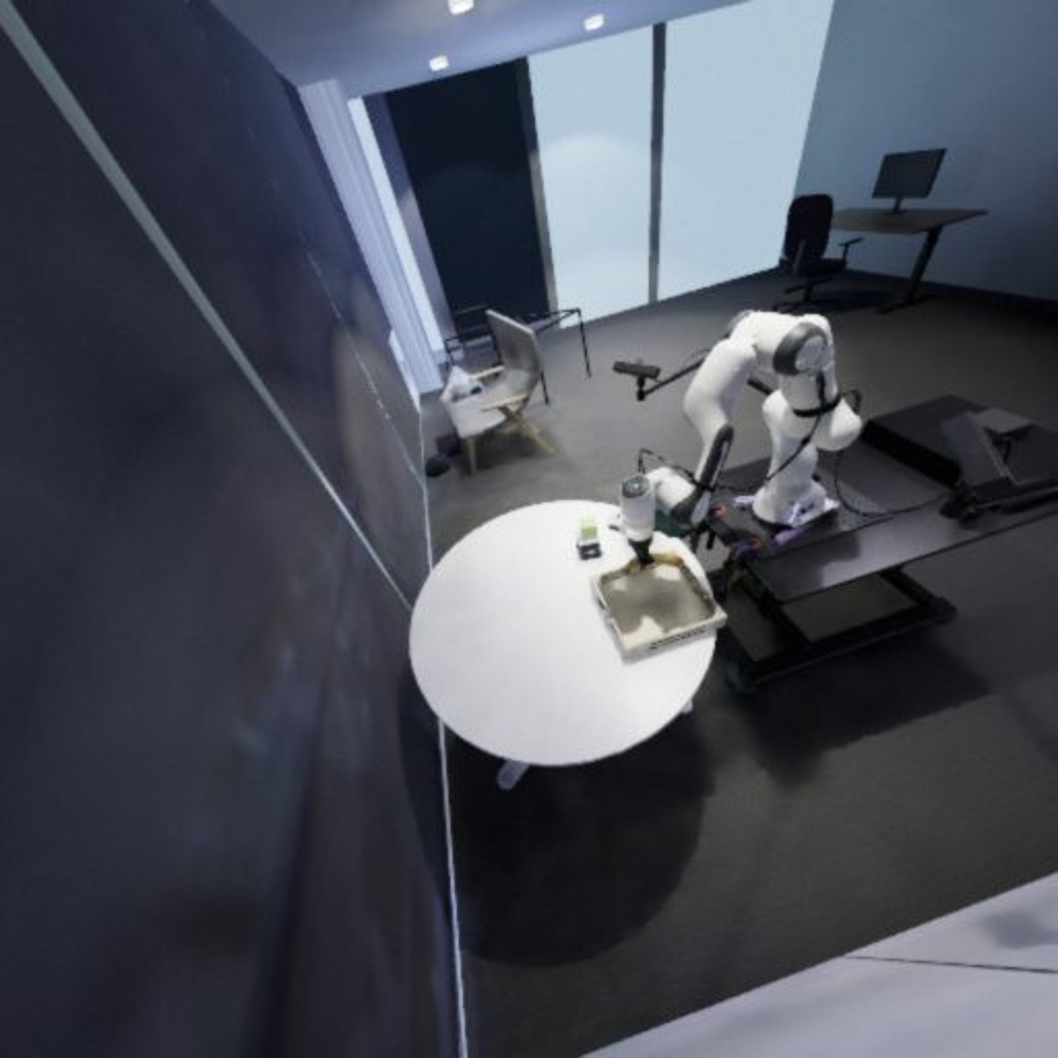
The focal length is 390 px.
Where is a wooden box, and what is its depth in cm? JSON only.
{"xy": [674, 606], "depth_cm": 117.8}
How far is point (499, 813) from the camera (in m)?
1.513
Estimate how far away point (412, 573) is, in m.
2.123
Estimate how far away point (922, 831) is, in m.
1.256
